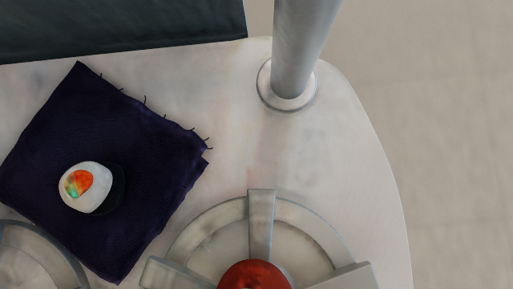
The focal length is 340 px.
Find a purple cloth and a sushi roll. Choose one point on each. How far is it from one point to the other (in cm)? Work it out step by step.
Purple cloth: at (157, 181), depth: about 22.3 cm
Sushi roll: at (86, 180), depth: about 19.4 cm
Offset across the image: about 3.2 cm
Depth offset = 22.3 - 19.4 = 2.9 cm
Straight-line distance = sqrt(offset across the image^2 + depth offset^2) = sqrt(3.2^2 + 2.9^2) = 4.3 cm
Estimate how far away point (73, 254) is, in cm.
22.2
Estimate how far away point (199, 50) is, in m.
0.24
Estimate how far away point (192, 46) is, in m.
0.24
